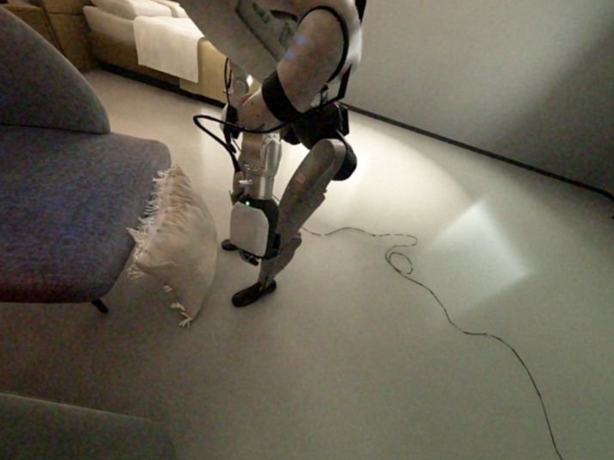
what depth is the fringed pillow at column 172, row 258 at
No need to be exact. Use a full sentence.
The distance between the camera and the fringed pillow at column 172, row 258 comes out to 57 centimeters.

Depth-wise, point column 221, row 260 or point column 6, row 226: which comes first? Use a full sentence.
Comparing point column 221, row 260 and point column 6, row 226, the smaller distance from the camera belongs to point column 6, row 226.

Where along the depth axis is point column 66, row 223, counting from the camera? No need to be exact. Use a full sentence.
Point column 66, row 223 sits 47 centimeters from the camera.

